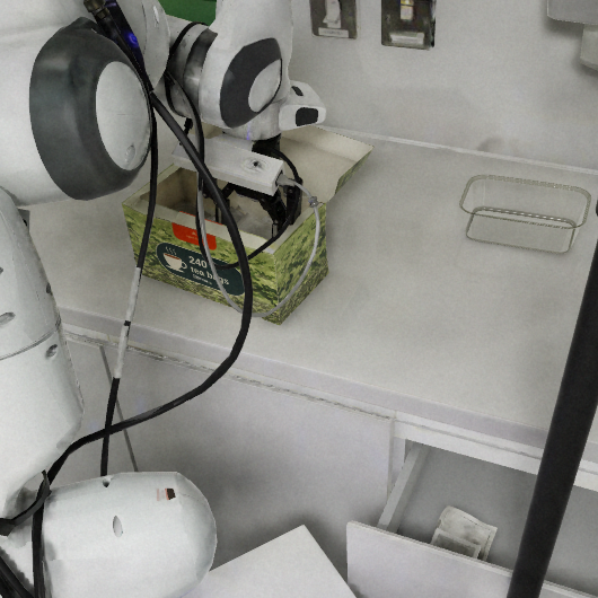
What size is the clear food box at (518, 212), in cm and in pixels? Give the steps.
Real size ≈ 17.9 cm
Opposite edges: (459, 203), (585, 223)
Size in the image = √((585 − 459)² + (223 − 203)²) = 128 px
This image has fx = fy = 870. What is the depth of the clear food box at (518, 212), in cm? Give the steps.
Distance = focal length × real size / size in the image = 870 × 17.9 / 128 = 121.7 cm
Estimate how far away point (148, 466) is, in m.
1.47
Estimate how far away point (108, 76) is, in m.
0.55
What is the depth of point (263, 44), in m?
0.92
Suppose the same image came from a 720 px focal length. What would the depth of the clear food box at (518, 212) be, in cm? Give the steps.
Distance = focal length × real size / size in the image = 720 × 17.9 / 128 = 100.7 cm
